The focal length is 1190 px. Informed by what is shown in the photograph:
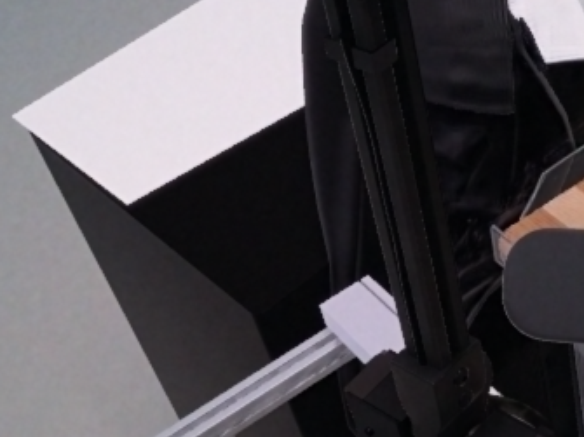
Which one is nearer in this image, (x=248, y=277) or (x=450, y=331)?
(x=450, y=331)

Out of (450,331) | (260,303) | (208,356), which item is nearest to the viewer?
(450,331)

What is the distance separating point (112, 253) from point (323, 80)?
0.284 m

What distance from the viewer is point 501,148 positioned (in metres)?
0.954

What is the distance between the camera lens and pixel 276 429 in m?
1.063

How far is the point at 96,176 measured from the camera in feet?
3.517

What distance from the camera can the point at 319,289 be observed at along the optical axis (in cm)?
92.7

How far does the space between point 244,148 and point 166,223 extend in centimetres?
10.4

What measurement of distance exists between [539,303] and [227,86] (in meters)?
0.862

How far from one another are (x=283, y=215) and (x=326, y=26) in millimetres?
228

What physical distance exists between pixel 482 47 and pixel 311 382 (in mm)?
361

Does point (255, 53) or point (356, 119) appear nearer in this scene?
point (356, 119)

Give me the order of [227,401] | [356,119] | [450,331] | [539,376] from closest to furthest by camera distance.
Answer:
[356,119] < [450,331] < [227,401] < [539,376]

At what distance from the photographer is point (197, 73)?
1154mm

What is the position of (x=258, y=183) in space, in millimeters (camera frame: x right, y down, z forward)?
(-28, -30, 1014)

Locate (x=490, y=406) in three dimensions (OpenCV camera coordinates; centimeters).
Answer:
(9.7, 9.3, 57.6)

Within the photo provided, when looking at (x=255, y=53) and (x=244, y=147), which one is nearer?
(x=244, y=147)

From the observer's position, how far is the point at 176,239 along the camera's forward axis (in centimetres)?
98.8

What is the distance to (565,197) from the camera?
2.734 ft

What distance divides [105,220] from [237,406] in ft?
1.260

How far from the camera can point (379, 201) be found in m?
0.440

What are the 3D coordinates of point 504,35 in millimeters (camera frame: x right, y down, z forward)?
(182, -157, 1010)

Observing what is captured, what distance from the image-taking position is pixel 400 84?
0.411 m
